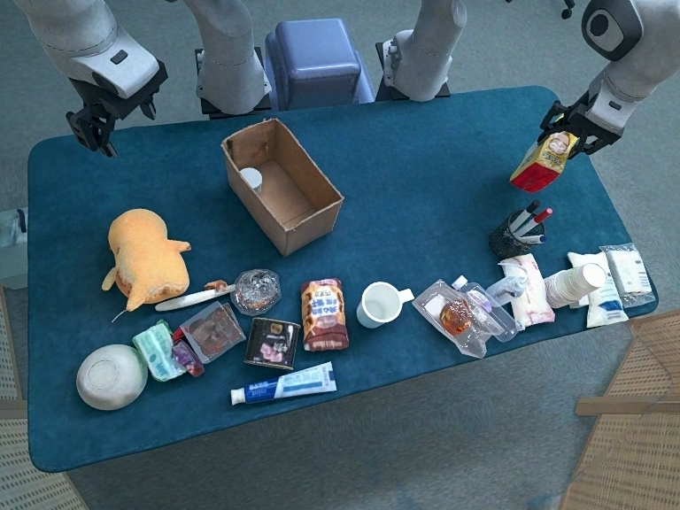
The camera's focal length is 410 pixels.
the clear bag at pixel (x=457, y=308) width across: 0.10 m
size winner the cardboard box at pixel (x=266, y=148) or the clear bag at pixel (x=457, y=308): the cardboard box
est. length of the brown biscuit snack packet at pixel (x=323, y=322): 0.14 m
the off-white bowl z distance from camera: 0.71 m
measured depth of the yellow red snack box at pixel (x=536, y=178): 0.90 m
